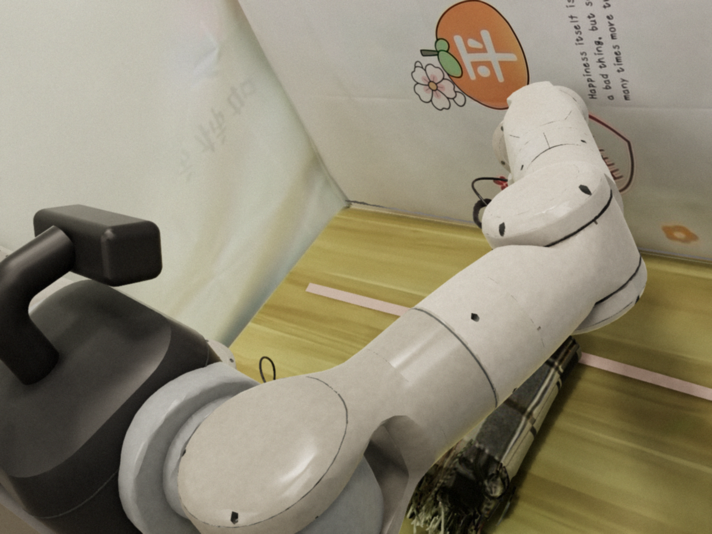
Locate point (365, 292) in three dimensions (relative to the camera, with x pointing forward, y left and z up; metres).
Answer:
(1.329, -0.016, -0.043)

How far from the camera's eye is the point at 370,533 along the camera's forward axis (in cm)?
50.1

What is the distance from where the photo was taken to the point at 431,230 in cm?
137.6

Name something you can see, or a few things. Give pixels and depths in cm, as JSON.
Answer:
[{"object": "pink ribbon", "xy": [678, 385], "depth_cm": 97.1}]

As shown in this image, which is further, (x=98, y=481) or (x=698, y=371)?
(x=698, y=371)

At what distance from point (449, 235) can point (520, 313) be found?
0.816 meters

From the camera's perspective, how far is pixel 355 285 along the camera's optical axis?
4.439ft

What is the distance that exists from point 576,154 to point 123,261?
38.7cm

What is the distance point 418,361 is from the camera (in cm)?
51.6

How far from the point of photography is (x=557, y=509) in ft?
3.026

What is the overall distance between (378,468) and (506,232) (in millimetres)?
195

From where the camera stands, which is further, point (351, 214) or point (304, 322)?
point (351, 214)

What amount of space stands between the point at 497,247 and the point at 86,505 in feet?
1.108

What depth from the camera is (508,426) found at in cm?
96.4

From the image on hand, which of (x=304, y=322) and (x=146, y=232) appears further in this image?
(x=304, y=322)

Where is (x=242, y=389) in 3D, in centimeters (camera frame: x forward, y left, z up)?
(56.8, 8.2, -8.8)

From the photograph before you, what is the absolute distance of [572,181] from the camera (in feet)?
1.906

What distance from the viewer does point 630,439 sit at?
94.8 centimetres
